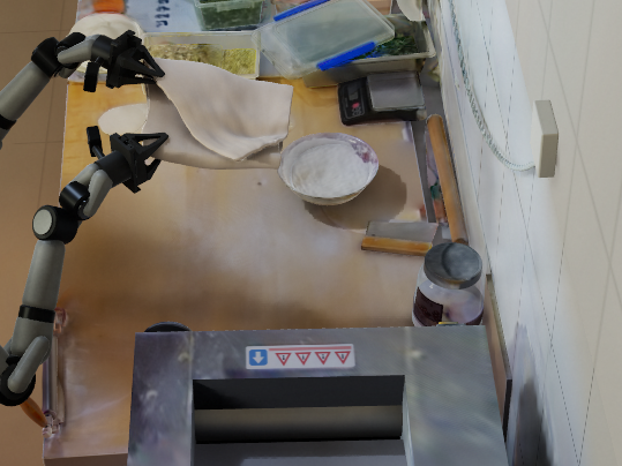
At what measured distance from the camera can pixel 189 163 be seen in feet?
9.613

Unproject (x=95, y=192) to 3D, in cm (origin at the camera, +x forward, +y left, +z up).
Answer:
(286.3, 38.1, 7.2)

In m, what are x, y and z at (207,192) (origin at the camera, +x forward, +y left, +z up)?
(3.631, 0.232, 0.092)

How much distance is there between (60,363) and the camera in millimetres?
3254

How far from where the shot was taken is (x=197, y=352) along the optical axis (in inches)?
106.85

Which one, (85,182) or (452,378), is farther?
(85,182)

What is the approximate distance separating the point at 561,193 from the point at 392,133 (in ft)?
4.483

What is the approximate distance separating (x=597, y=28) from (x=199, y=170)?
1.696 m

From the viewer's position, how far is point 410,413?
8.581ft

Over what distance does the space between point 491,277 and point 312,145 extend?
63.7 centimetres

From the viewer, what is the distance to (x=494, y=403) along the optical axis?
8.641ft

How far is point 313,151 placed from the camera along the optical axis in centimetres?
364.2

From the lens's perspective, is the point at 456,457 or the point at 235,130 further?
the point at 235,130

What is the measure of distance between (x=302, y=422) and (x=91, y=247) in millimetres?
950

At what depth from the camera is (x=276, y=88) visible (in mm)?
3067

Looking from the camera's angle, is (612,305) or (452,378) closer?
(612,305)

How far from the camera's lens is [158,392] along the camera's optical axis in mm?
2645
